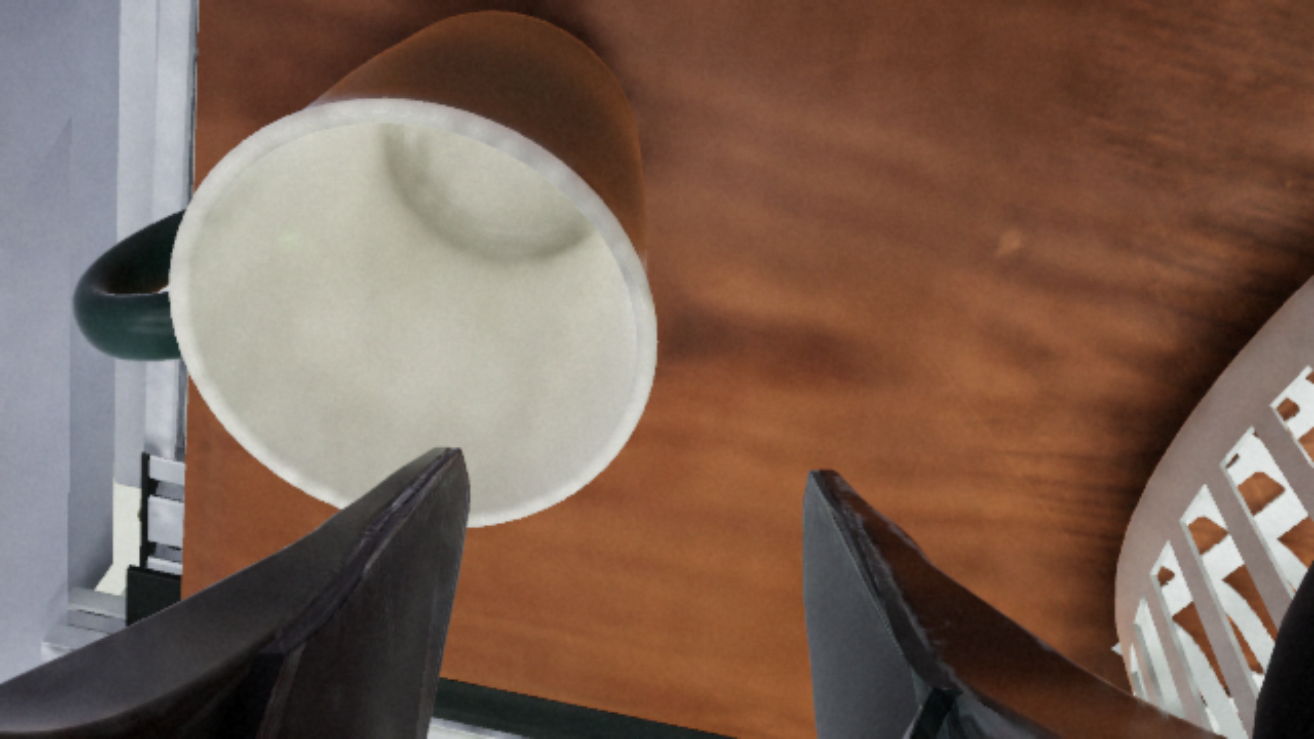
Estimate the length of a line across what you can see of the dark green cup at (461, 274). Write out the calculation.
Actual span ≈ 10.2 cm
Opposite edges: (244, 449), (638, 133)
Apparent span = √((638 - 244)² + (449 - 133)²) = 505 px
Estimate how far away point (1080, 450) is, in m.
0.329
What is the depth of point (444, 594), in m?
0.142
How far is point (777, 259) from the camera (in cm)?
29.8
